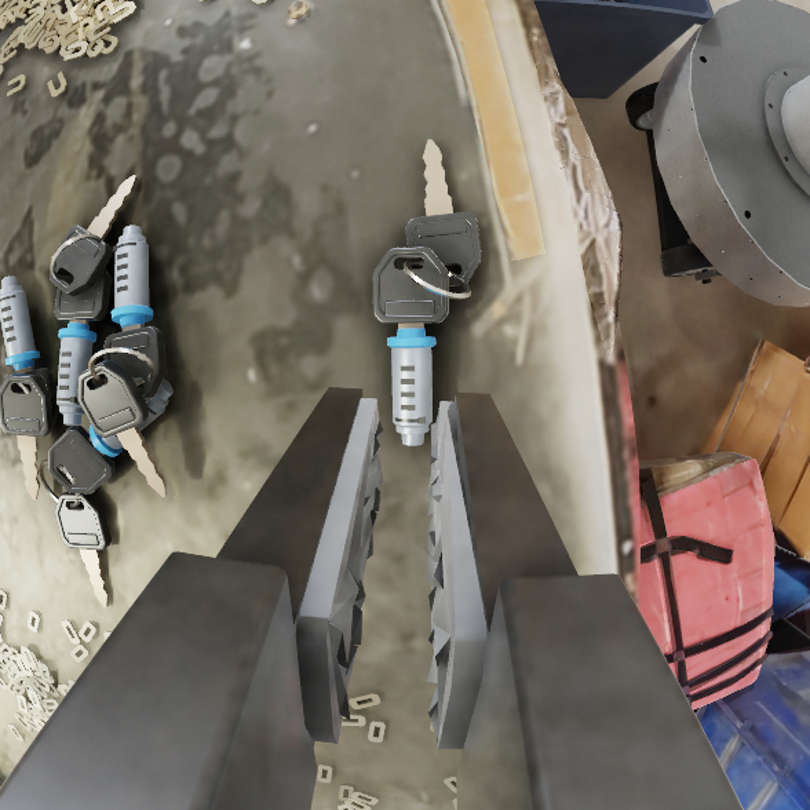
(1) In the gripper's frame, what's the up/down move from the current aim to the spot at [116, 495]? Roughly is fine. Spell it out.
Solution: Three inches down.
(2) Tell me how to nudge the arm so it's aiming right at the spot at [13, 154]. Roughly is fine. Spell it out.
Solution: Seven inches left, two inches up.
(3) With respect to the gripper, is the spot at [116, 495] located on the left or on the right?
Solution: Left.
